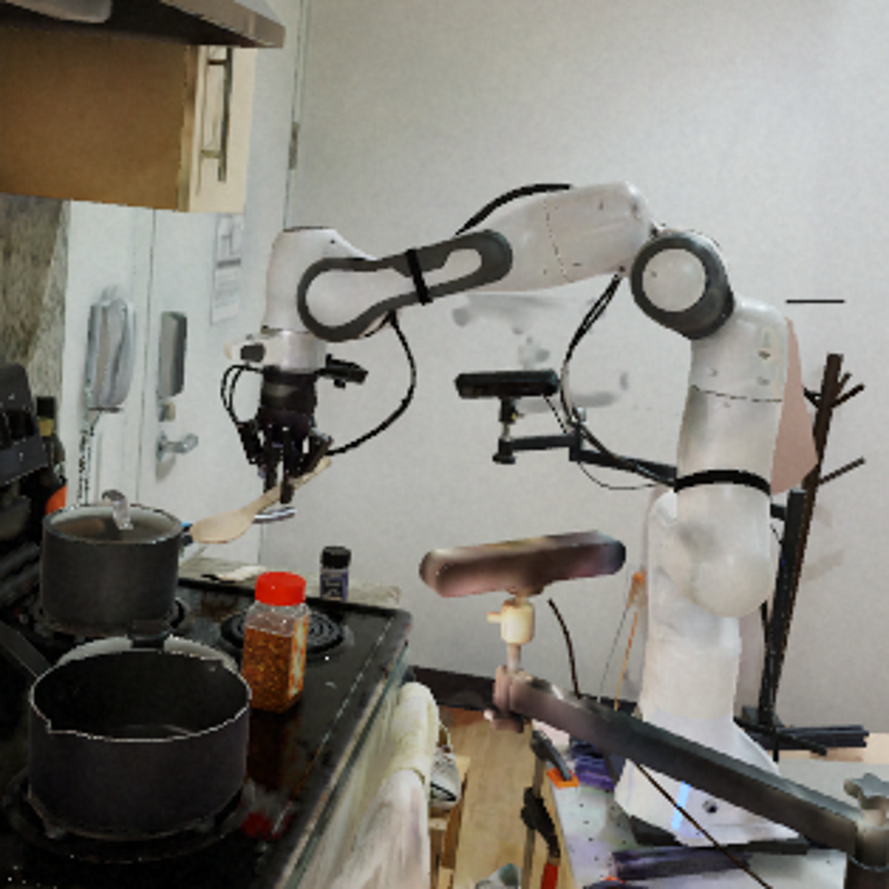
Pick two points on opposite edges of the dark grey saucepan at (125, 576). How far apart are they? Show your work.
Real size ≈ 17.1 cm
Edges: (40, 580), (178, 575)
Apparent size = √((178 − 40)² + (580 − 575)²) = 138 px
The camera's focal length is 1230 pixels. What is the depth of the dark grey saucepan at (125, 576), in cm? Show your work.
Distance from the camera = focal length × real size / apparent size = 1230 × 17.1 / 138 = 152.4 cm
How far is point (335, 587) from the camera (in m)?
1.810
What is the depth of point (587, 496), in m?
3.438
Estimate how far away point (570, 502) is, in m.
3.448
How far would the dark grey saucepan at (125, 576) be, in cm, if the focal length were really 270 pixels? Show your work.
Distance from the camera = focal length × real size / apparent size = 270 × 17.1 / 138 = 33.5 cm
